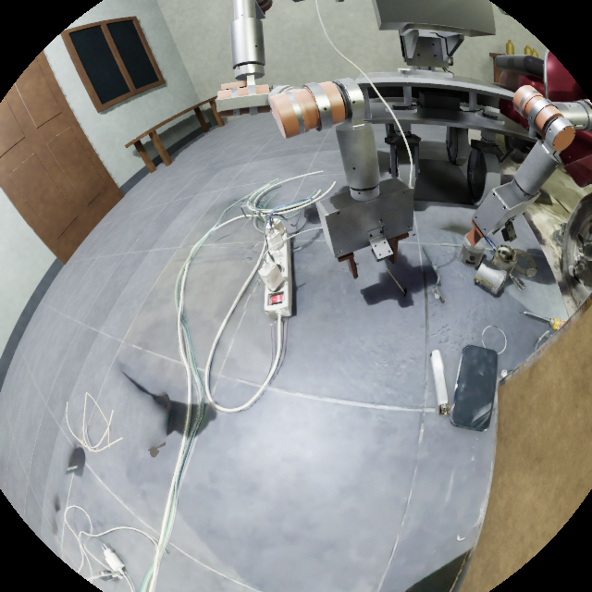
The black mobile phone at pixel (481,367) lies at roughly 0.33 metres from the camera.
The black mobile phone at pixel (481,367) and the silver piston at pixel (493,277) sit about 0.19 metres from each other.
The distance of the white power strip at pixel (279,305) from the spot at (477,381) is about 0.41 metres.
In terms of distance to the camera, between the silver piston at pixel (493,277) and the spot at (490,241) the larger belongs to the spot at (490,241).
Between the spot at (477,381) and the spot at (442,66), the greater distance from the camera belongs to the spot at (442,66).
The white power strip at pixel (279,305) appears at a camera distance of 0.50 metres.
